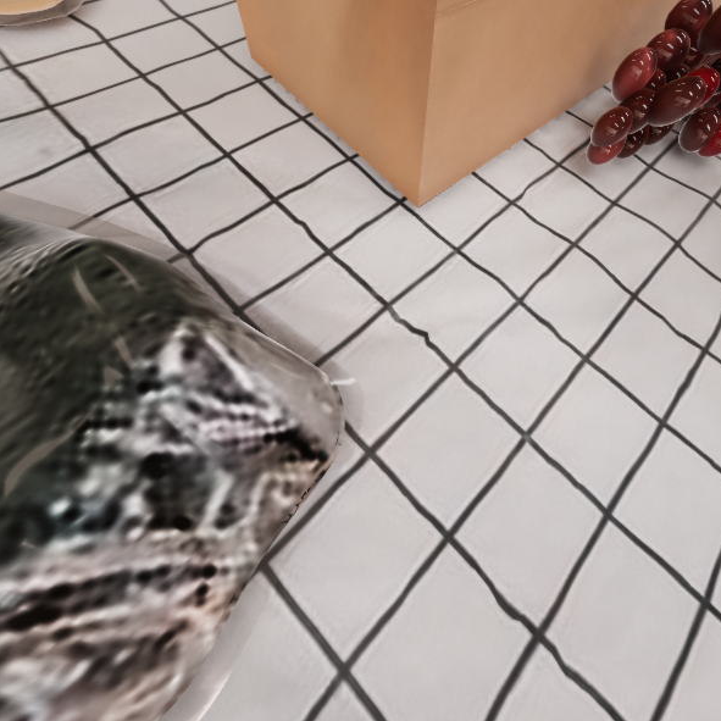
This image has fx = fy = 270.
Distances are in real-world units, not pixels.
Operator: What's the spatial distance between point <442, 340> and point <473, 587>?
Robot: around 8.7 cm
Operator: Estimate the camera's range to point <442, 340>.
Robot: around 11.2 cm
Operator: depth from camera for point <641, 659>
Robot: around 7.8 cm
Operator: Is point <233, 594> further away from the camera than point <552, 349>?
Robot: no
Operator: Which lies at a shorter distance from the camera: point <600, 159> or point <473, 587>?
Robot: point <473, 587>
